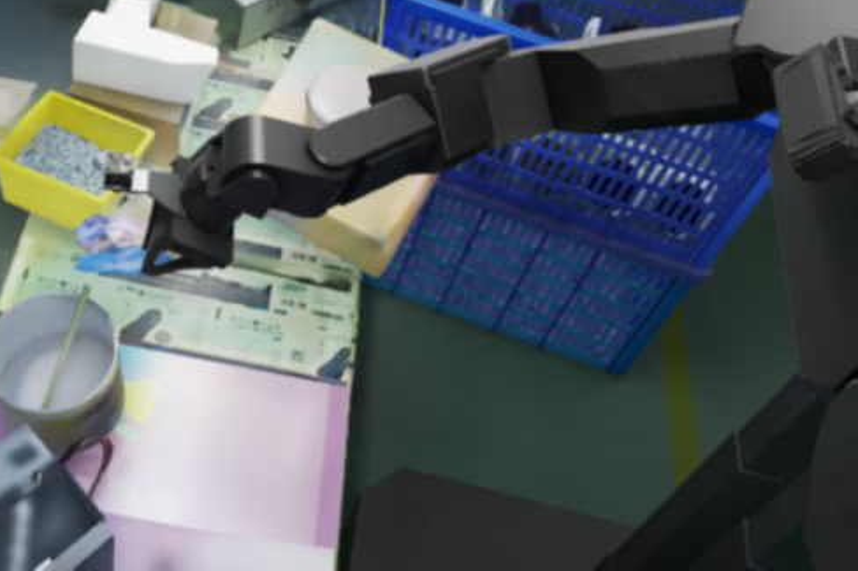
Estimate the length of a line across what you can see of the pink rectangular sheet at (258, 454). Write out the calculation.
True size ≈ 23.7 cm
Edges: (114, 428), (342, 470)
Size in pixels = sqrt((342 - 114)^2 + (470 - 428)^2) = 232 px
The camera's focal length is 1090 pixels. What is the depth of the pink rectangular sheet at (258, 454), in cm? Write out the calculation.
Depth = focal length * true size / size in pixels = 1090 * 23.7 / 232 = 111.3 cm
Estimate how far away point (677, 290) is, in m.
1.98
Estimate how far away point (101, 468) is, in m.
1.04
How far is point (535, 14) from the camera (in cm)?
213.8
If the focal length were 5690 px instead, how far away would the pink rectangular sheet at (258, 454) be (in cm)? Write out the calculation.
Depth = focal length * true size / size in pixels = 5690 * 23.7 / 232 = 581.3 cm
